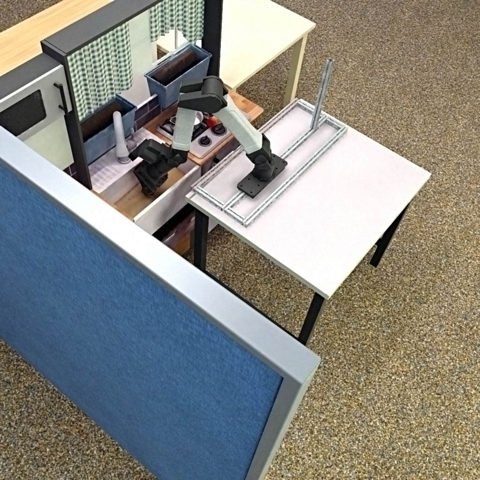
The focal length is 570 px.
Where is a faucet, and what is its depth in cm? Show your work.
Position in the image: (123, 152)
Opposite edges: (113, 113), (122, 157)
Apparent size = √((122 − 113)² + (157 − 113)²) = 45 px
Real size ≈ 14.1 cm
Depth = focal length × real size / apparent size = 570 × 14.1 / 45 = 178.6 cm
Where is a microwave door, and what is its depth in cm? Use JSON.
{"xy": [30, 105], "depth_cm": 145.9}
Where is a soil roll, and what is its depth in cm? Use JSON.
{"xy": [165, 73], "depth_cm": 201.2}
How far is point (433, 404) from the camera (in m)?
2.093
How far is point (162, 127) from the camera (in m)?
2.033
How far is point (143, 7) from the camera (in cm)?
159.6
